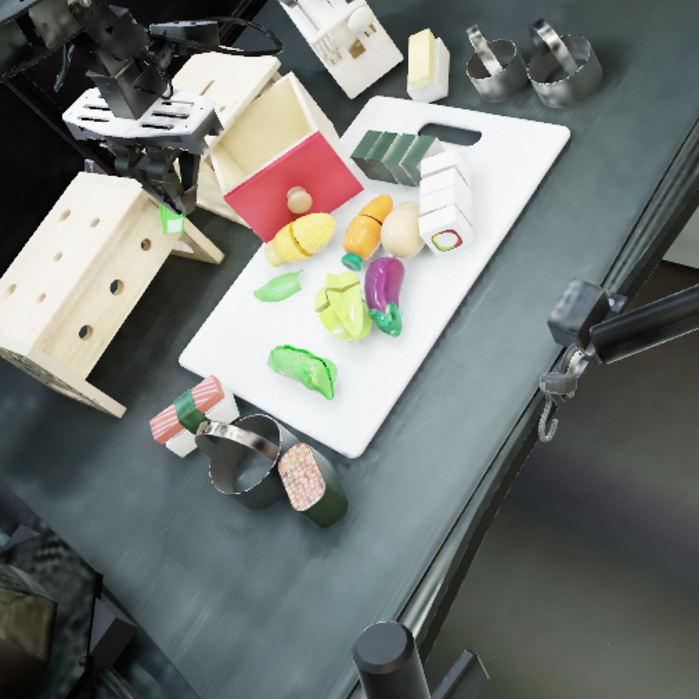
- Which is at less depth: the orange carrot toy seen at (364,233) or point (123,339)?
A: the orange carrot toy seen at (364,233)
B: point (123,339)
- A
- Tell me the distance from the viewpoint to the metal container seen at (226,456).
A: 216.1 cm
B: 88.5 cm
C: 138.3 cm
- B
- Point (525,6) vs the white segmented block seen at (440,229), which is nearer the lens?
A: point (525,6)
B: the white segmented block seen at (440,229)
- B
